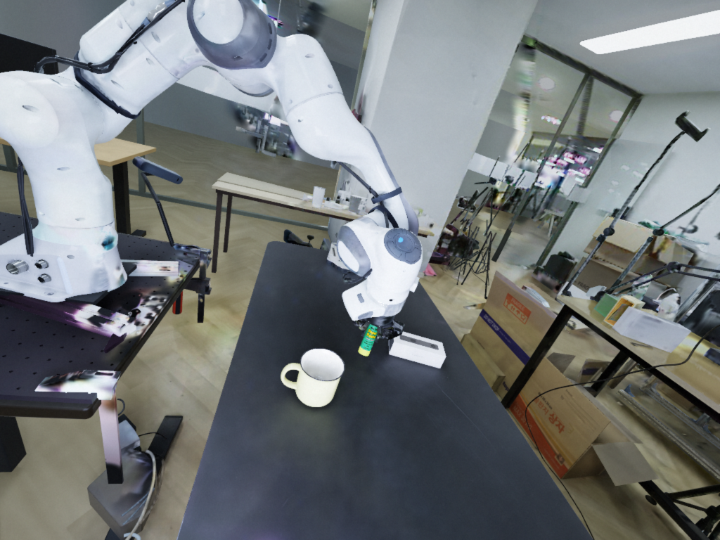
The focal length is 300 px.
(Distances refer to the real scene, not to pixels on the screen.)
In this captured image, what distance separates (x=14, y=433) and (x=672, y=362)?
7.699 feet

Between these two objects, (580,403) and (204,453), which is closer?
(204,453)

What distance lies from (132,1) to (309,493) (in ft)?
2.655

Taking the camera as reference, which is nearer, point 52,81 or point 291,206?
point 52,81

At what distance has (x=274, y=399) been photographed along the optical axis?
2.025ft

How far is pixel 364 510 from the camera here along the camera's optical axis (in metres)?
0.481

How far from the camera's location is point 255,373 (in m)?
0.664

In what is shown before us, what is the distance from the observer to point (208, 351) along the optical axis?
162.5 centimetres

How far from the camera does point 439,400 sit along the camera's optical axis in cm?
74.3

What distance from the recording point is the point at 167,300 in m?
0.708

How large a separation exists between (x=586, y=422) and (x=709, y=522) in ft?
2.058

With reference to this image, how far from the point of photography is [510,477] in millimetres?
605

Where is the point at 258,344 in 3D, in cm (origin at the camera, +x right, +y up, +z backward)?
(-25.4, -18.6, -74.5)

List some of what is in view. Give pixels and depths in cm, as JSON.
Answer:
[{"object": "yellow mug", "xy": [328, 367], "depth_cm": 67.6}]

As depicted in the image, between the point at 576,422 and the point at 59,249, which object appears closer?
the point at 59,249

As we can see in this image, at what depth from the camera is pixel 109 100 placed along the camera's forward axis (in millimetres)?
522

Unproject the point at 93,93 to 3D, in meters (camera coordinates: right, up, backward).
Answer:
(-0.454, 0.301, -0.508)

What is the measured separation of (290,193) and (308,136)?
195.5 cm
